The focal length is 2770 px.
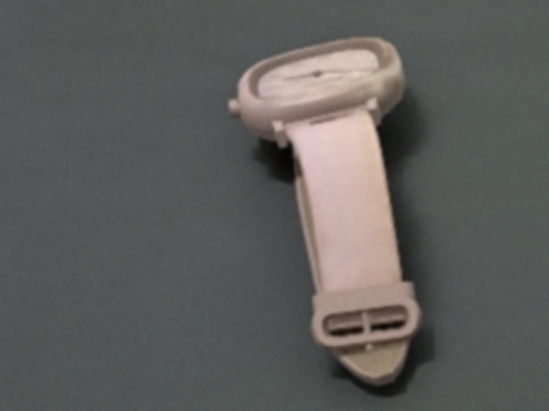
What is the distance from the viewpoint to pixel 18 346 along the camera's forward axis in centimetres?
53.5

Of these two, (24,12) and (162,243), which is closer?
(162,243)

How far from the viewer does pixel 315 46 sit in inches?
22.76

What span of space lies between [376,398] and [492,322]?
0.03 m

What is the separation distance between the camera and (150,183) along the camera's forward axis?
57.3 cm

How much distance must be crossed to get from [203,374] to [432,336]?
0.142ft

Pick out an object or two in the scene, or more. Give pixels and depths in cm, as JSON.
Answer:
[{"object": "pink watch", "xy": [299, 110], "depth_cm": 55.0}]

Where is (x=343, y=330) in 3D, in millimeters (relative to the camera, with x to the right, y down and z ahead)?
(13, 23, 508)

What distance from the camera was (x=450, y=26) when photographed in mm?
598

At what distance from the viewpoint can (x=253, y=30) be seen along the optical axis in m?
0.61

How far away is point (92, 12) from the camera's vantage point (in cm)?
63.8

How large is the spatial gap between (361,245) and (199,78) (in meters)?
0.11

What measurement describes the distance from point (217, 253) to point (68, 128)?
67 millimetres

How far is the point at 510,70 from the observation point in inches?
22.77

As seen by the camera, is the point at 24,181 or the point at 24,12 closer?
the point at 24,181

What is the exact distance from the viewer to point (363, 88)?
1.803ft

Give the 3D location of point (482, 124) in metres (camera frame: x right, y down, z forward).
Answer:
(0.042, -0.017, 0.564)
